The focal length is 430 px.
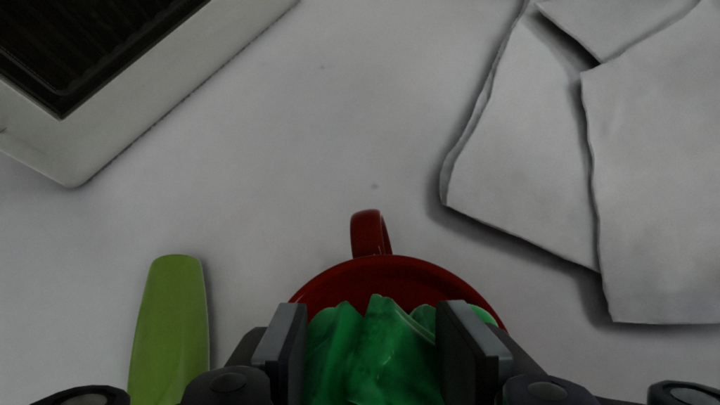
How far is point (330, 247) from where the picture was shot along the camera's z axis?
258 mm

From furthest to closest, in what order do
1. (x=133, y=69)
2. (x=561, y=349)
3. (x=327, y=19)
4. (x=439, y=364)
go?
(x=327, y=19) → (x=133, y=69) → (x=561, y=349) → (x=439, y=364)

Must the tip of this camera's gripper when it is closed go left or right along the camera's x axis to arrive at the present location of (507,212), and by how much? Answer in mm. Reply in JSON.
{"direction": "right", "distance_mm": 73}

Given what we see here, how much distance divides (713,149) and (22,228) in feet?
1.42

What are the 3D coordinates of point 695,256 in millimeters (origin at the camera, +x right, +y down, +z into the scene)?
(155, 25, 200)

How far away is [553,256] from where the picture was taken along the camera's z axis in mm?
230

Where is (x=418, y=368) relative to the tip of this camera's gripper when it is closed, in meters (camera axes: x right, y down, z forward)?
(0.010, 0.005, -0.010)

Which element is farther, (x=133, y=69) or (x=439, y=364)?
(x=133, y=69)

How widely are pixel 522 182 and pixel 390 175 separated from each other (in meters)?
0.08

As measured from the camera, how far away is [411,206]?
0.846 feet

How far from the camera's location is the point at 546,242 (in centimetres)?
21.8

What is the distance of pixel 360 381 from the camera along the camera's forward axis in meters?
0.09

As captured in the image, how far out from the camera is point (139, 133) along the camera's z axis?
12.60 inches

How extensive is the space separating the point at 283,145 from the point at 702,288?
242 mm

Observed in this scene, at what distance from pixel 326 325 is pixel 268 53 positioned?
0.914ft

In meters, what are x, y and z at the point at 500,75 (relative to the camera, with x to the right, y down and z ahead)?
(0.084, -0.075, 0.257)

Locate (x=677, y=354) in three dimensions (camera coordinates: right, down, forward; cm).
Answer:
(14.8, 7.1, 20.1)

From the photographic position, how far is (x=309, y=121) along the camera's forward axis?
0.30 metres

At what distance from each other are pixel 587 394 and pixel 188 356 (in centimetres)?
20.6

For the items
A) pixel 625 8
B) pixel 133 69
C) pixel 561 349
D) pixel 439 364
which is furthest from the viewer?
pixel 133 69

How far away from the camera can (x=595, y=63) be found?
257mm

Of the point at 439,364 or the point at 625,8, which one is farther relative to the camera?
the point at 625,8

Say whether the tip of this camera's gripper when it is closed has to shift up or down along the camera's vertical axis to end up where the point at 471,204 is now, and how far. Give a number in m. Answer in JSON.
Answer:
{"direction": "up", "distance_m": 0.032}

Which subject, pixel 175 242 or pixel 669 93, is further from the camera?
pixel 175 242

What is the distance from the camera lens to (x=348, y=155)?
0.922 ft

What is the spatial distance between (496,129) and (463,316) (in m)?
0.17

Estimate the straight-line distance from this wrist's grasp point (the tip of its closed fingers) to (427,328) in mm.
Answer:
21
